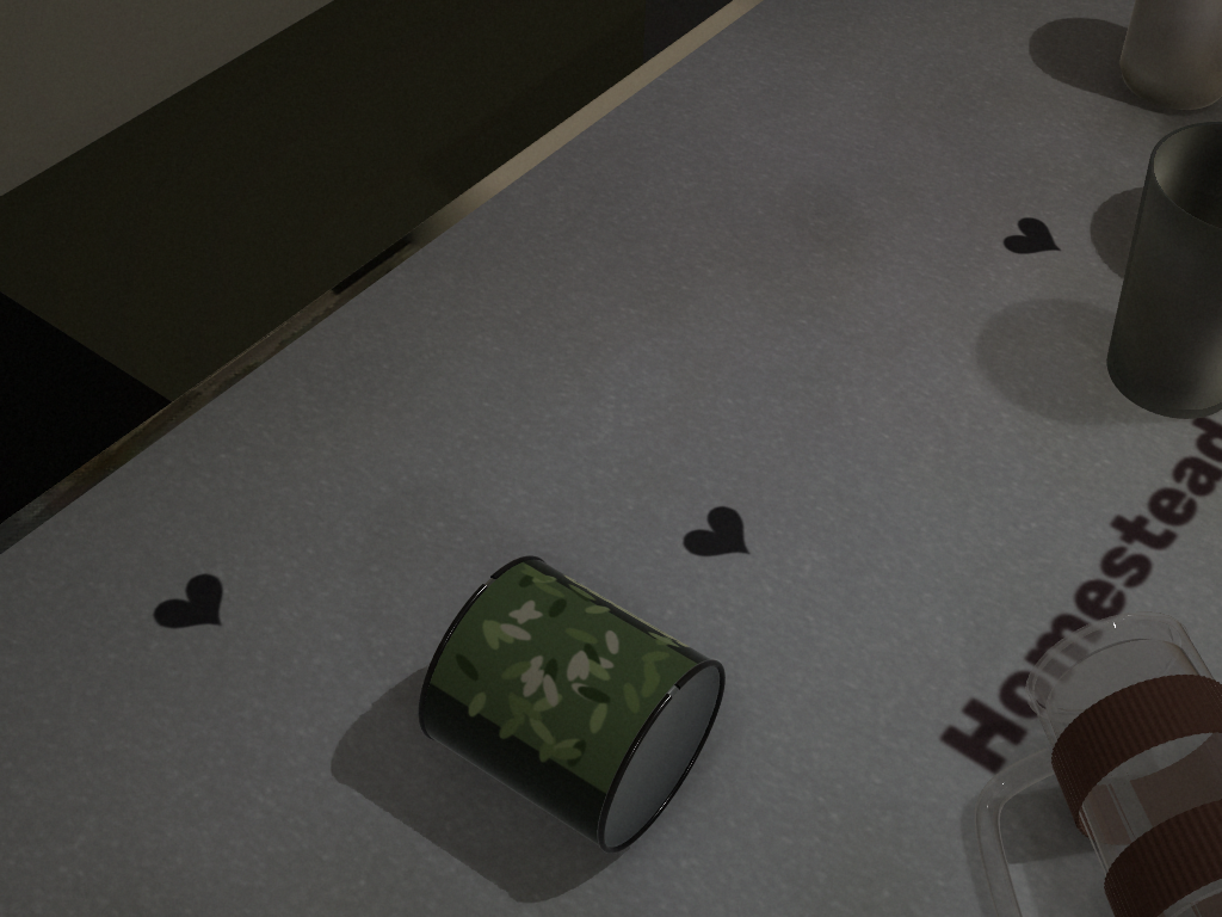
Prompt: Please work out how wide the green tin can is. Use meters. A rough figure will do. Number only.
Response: 0.07

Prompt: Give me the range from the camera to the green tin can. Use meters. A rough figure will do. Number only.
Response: 0.56

